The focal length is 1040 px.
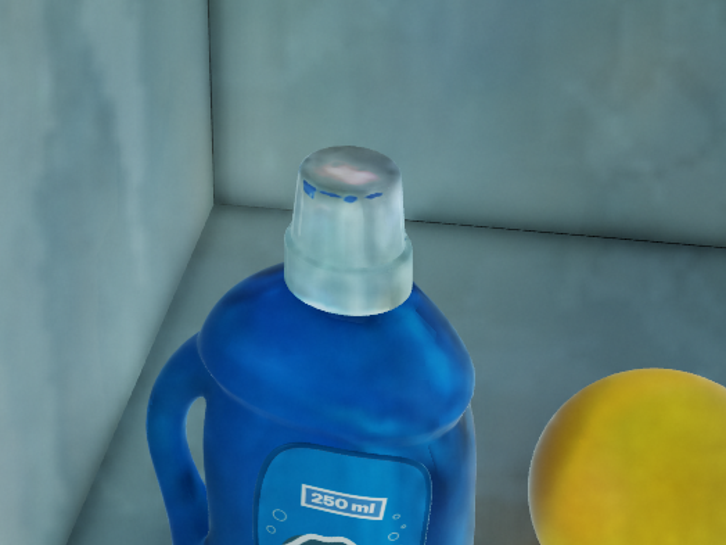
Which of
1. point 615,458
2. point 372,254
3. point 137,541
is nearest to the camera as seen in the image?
point 372,254

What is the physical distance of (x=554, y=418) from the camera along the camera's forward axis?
0.868ft

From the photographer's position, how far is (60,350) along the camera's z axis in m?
0.260

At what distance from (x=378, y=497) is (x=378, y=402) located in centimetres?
2.4

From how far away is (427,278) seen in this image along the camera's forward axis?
0.402 meters

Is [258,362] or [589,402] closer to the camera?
[258,362]

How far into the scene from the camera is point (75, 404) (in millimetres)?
276

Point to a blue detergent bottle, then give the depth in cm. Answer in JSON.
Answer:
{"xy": [377, 416], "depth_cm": 19.7}

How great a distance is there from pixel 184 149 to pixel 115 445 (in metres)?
0.119

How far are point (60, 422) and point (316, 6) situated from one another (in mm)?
199

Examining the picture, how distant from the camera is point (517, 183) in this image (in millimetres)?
425

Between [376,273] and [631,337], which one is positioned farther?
[631,337]

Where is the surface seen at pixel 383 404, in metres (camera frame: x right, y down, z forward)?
(0.004, 0.025, 0.196)

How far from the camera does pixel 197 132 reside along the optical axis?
39.8 centimetres

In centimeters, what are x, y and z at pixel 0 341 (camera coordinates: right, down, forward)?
(-7.9, 1.5, 22.1)

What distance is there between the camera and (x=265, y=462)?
207 mm

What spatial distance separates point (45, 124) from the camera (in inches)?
9.30

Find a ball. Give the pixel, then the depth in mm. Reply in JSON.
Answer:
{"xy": [650, 443], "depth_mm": 239}

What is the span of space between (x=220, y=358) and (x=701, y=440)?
0.368ft
